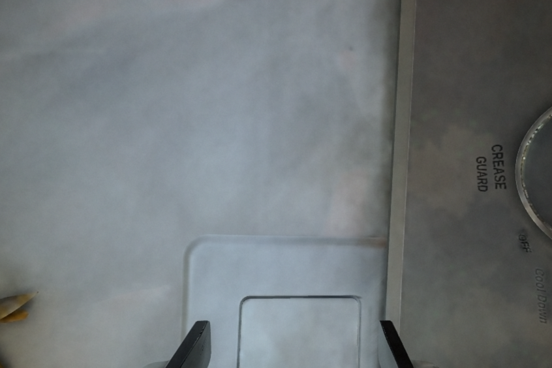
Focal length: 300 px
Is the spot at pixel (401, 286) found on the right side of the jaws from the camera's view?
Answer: yep
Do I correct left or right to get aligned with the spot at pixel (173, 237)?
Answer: That's left.
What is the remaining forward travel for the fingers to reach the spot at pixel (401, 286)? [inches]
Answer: The spot at pixel (401, 286) is 1.2 in ahead.
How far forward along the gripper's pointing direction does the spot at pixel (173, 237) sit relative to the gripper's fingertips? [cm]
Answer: I'd say 4.0 cm.
